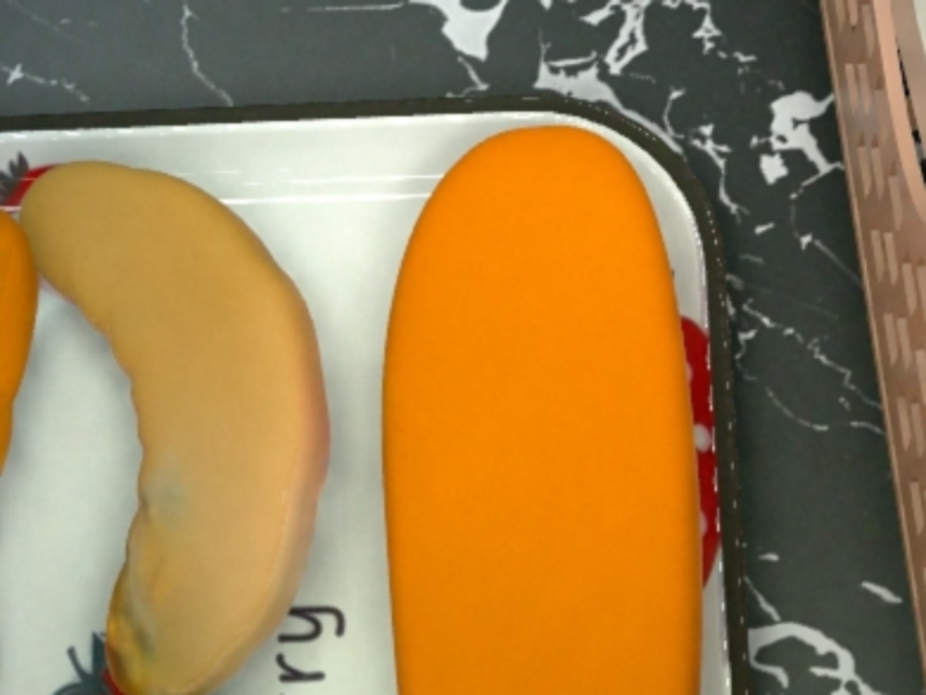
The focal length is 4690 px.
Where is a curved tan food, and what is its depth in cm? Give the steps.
Pixel: (240, 454)
Endpoints: (146, 168), (244, 664)
Apparent span = √((244 − 146)² + (664 − 168)²) = 506 px
Real span ≈ 11.9 cm
Distance = focal length × real span / apparent span = 4690 × 11.9 / 506 = 110.3 cm
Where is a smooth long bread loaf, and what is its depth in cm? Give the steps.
Pixel: (504, 646)
Endpoints: (382, 442), (695, 442)
Apparent span = 695 − 382 = 313 px
Real span ≈ 7.2 cm
Distance = focal length × real span / apparent span = 4690 × 7.2 / 313 = 107.9 cm
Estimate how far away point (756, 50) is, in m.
1.150
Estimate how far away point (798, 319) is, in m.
1.133
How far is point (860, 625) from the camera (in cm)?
111.3
